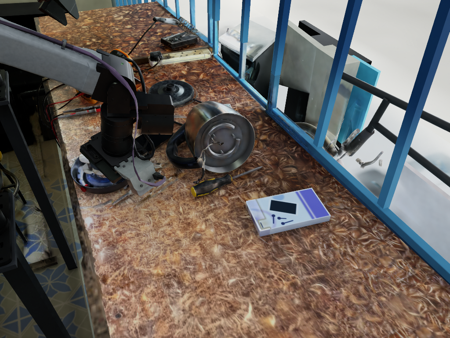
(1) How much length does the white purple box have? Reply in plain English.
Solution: About 169 millimeters.
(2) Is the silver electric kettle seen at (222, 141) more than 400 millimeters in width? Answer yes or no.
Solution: No.
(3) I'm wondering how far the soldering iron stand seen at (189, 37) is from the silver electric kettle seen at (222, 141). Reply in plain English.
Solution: About 728 millimeters apart.
